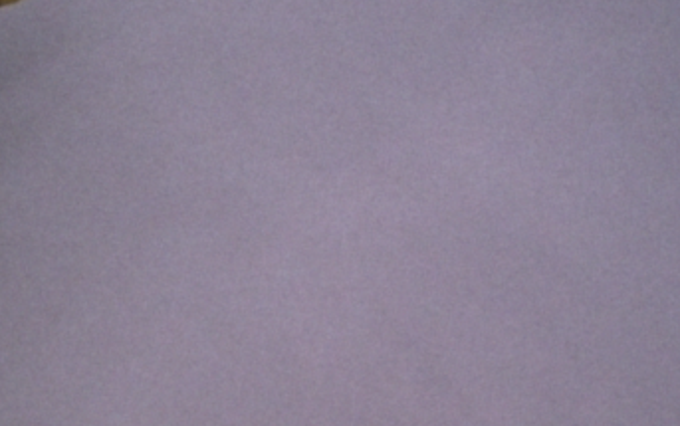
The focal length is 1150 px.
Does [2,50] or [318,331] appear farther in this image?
[2,50]

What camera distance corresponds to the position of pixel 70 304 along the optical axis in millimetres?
221

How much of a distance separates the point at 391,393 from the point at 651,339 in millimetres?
66

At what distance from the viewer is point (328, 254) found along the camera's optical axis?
0.250 m

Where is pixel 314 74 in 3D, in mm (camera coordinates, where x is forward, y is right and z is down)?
(291, -6, -35)

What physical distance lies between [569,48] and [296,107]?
93mm

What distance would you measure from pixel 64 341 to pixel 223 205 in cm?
5.2

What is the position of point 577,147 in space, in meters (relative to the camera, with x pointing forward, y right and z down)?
(0.301, 0.060, -0.017)

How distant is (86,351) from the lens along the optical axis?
215mm

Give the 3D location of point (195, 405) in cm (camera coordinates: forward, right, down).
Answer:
(21.5, -2.7, 3.6)

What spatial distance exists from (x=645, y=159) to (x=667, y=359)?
6.6cm

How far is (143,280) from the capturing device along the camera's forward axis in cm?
23.0

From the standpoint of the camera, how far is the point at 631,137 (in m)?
0.310

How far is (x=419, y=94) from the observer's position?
11.70 inches

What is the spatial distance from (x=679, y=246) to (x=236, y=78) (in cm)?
11.4

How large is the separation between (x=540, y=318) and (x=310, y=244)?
0.171 feet

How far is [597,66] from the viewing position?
0.328m

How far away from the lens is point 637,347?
258 millimetres

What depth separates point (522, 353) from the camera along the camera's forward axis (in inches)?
9.73
